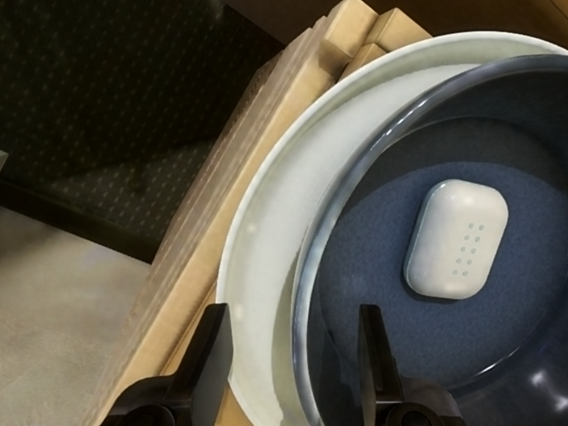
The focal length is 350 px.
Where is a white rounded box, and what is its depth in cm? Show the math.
Position in the image: (449, 267)
Opposite edges: (437, 297), (473, 183)
Span in the image = √((473 - 437)² + (297 - 183)²) = 120 px
Actual span ≈ 5.8 cm
Distance from the camera = focal length × actual span / span in the image = 350 × 5.8 / 120 = 16.9 cm
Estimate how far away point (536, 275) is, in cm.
19.8
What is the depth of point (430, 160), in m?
0.171
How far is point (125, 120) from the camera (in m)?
0.810
